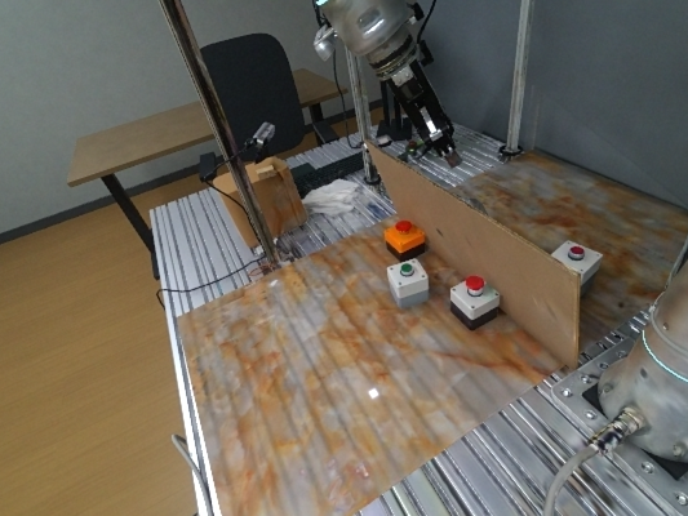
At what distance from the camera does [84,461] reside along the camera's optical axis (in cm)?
153.9

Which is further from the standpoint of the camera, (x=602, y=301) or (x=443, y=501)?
(x=602, y=301)

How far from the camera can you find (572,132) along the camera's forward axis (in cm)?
111.6

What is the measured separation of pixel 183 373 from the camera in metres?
0.840

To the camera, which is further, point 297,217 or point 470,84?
point 470,84

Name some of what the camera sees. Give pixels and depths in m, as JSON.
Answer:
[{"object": "black keyboard", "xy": [331, 173], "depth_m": 1.354}, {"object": "brown divider", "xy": [551, 283], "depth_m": 0.533}, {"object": "orange box", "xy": [398, 236], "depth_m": 0.948}]

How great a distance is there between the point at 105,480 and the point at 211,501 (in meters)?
1.162

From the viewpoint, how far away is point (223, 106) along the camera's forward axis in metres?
1.894

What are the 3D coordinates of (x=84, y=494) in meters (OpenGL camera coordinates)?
(-0.957, -0.876, -1.437)

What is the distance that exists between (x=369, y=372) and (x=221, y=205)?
2.879 ft

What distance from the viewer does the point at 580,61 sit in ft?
3.306

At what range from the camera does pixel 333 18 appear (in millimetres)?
499

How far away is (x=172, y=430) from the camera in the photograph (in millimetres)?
1569

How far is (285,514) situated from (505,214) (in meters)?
0.859

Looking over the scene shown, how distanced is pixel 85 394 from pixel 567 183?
7.009 feet

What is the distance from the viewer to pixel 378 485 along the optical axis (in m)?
0.590

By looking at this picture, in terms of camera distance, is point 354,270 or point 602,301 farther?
point 354,270

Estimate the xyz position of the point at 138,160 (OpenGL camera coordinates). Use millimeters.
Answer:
(-1009, 480, -1911)
